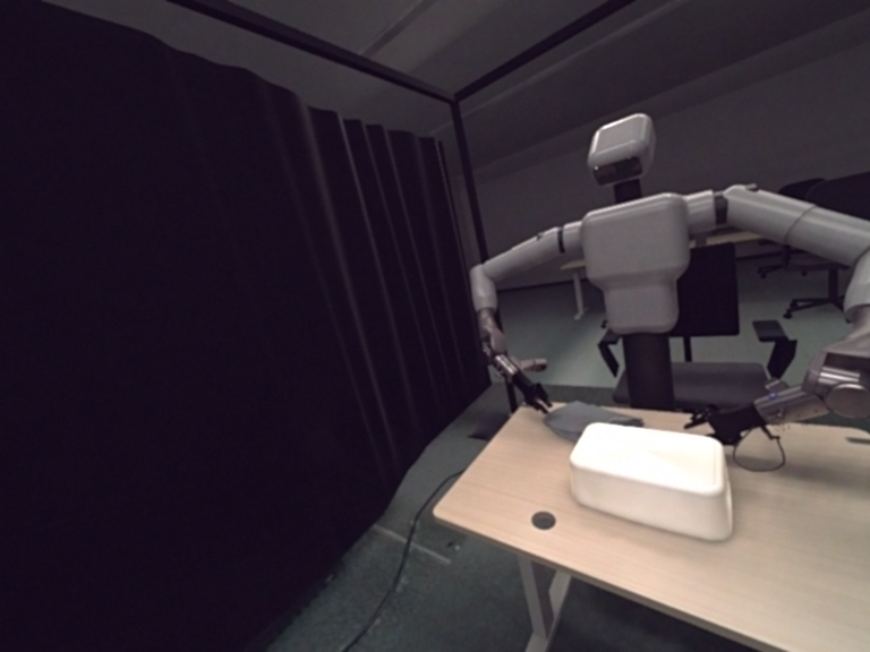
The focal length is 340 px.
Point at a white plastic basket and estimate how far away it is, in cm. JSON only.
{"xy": [632, 473], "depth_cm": 65.5}
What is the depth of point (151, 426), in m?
0.99
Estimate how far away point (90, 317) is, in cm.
91.2
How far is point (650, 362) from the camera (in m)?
1.03
